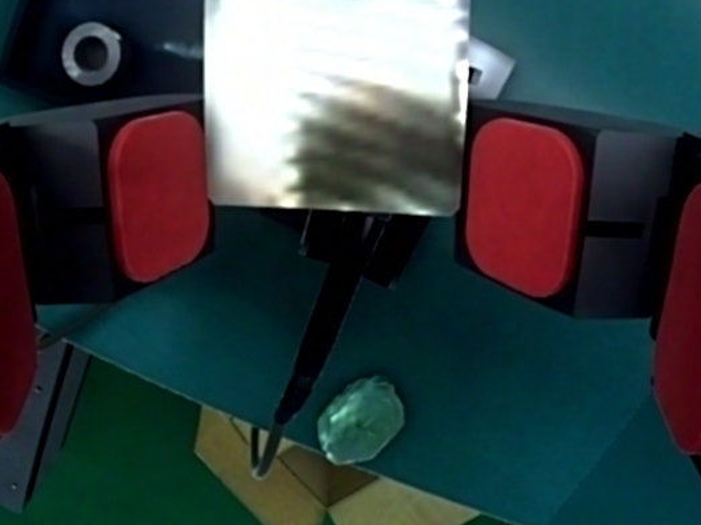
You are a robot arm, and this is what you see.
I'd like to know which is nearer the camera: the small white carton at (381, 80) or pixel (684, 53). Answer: the small white carton at (381, 80)
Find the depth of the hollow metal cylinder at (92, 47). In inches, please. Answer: 10.9 inches
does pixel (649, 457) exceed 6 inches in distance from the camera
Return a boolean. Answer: true
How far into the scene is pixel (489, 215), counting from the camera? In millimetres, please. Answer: 134 millimetres
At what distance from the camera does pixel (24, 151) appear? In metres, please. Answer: 0.112 metres
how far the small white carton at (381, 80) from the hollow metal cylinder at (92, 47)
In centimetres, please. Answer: 20.1 centimetres
